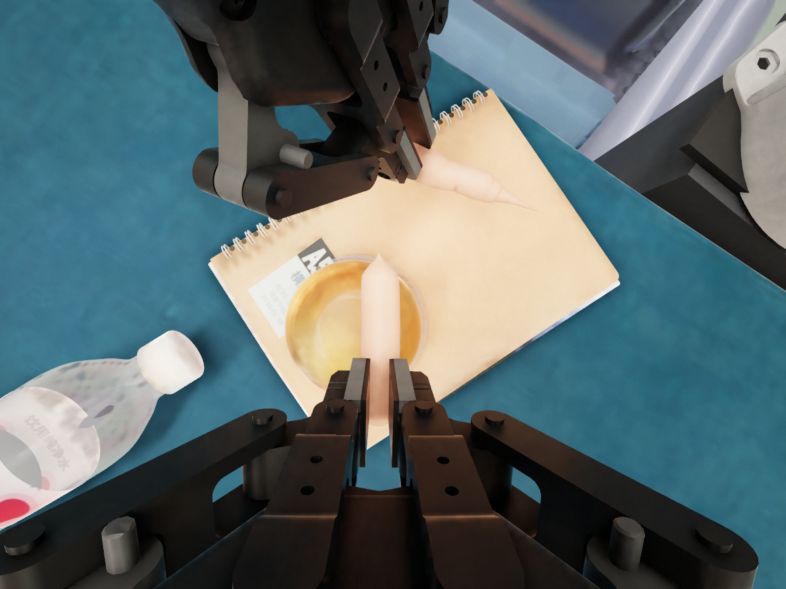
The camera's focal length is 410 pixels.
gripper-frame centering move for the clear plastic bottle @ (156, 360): left by 11.5 centimeters, then down by 1.2 centimeters
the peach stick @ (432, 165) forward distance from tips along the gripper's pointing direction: 6.0 centimeters
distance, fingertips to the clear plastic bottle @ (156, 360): 13.3 centimeters
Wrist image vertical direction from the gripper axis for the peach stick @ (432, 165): up
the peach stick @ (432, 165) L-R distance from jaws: right by 2.5 centimeters
